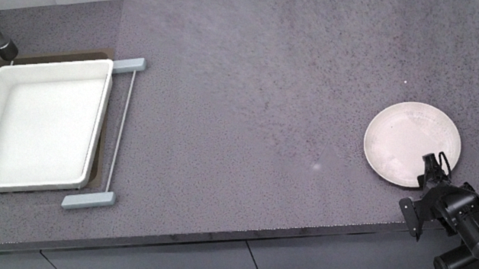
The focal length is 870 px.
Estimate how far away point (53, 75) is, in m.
2.001
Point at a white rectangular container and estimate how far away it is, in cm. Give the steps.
Position in the image: (44, 105)
Edges: (41, 190), (67, 61)
Size in pixels = sqrt((67 - 41)^2 + (190 - 61)^2) = 132 px
Actual size: about 30.5 cm
Distance from the camera = focal length * actual size / size in pixels = 870 * 30.5 / 132 = 201.0 cm
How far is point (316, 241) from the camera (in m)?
1.871
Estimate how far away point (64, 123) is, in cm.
195.7
